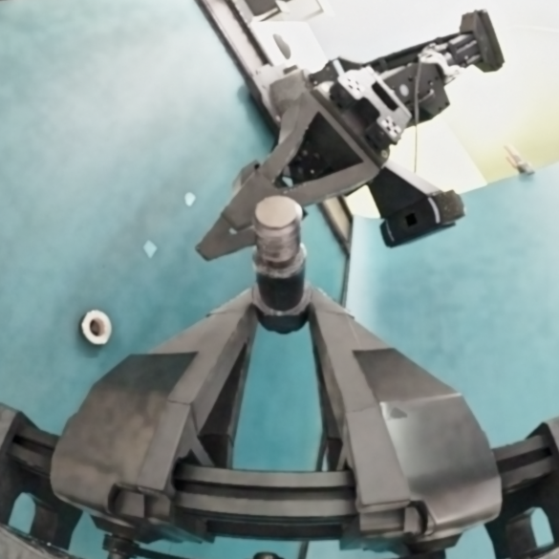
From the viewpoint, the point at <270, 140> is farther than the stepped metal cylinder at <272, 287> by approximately 50.9 centimeters.
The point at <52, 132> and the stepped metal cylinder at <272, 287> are 26.8 centimeters apart.
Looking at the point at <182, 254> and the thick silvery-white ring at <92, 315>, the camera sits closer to the thick silvery-white ring at <92, 315>.
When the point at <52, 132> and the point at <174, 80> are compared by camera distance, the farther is the point at <174, 80>.
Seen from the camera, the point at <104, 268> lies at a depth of 25.7 centimeters.
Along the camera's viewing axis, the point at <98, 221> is 25.9 centimeters out.
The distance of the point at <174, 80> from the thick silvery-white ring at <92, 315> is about 33.5 centimeters.
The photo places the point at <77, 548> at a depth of 15.7 centimeters.
